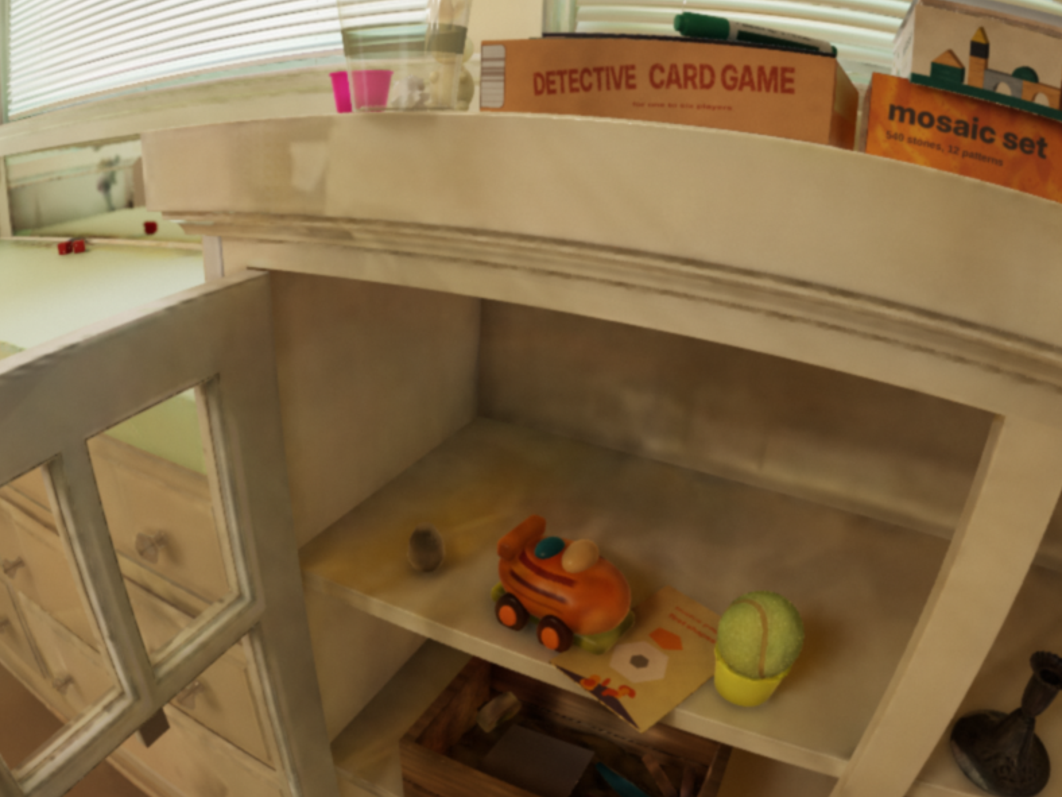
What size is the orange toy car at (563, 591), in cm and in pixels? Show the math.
Physical size ≈ 12.1 cm
Opposite edges: (498, 560), (633, 625)
Size in the image = √((633 − 498)² + (625 − 560)²) = 150 px
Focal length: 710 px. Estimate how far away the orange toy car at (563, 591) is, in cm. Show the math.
Depth = focal length × physical size ÷ size in the image = 710 × 12.1 ÷ 150 = 57.3 cm
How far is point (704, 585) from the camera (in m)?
0.617
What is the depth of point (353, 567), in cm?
63.1
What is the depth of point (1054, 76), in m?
0.269
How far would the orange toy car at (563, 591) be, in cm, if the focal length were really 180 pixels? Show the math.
Depth = focal length × physical size ÷ size in the image = 180 × 12.1 ÷ 150 = 14.5 cm
